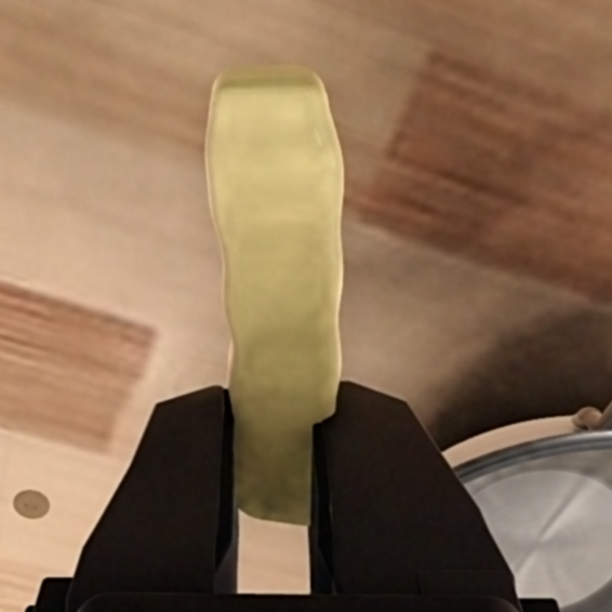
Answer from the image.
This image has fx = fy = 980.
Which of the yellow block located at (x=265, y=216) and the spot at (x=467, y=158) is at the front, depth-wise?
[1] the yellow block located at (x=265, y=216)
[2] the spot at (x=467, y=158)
[1]
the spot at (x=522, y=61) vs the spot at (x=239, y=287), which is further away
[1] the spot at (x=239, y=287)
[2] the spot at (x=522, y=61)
[2]
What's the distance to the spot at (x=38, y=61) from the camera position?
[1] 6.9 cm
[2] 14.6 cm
[2]
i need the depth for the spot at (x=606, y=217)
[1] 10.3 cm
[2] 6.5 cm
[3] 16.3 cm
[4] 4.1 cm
[3]
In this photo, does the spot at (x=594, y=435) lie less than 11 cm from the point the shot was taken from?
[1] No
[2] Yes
[1]
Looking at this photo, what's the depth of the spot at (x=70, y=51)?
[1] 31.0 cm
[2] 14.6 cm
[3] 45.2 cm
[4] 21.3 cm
[2]
